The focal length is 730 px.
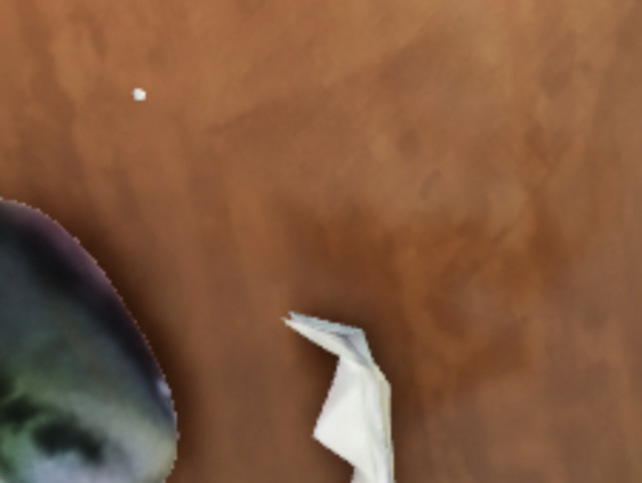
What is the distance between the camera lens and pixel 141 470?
0.732ft

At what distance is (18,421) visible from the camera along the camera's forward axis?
0.703ft

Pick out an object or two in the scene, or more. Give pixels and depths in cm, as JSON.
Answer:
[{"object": "black computer mouse", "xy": [69, 432], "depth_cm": 21.5}]

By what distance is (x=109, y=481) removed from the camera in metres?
0.220

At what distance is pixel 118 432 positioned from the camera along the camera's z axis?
0.218 m
